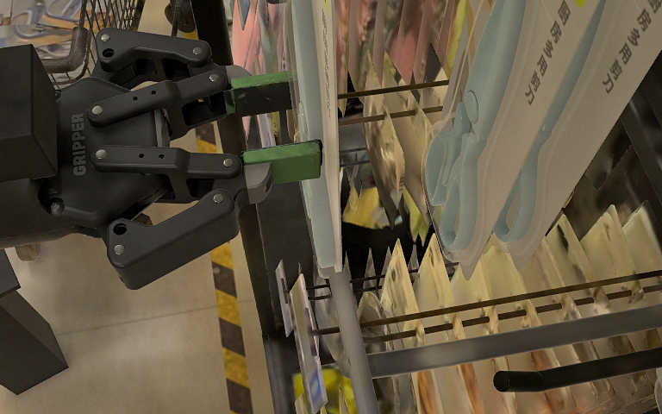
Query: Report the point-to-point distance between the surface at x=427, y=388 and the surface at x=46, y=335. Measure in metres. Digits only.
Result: 1.176
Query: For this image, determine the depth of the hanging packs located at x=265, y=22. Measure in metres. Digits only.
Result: 0.810
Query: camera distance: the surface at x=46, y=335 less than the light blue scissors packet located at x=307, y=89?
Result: no
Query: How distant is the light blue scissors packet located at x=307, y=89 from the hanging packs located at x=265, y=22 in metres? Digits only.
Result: 0.533
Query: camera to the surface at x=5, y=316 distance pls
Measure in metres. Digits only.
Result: 1.277
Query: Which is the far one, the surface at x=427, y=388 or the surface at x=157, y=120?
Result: surface at x=427, y=388
